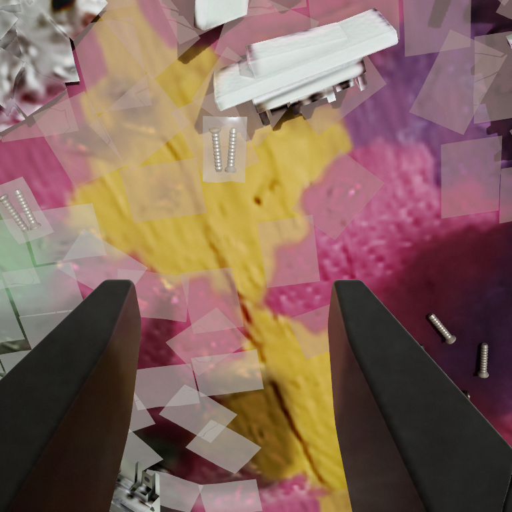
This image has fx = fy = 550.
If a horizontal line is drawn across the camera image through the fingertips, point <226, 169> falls above it.
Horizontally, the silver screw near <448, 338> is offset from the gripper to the right.
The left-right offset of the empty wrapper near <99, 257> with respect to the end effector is 5.7 cm left.
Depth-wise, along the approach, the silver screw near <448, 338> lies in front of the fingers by 9.2 cm.
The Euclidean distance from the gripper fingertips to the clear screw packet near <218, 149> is 11.4 cm.
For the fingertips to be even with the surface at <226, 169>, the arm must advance 10.8 cm.
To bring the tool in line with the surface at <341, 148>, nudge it right.
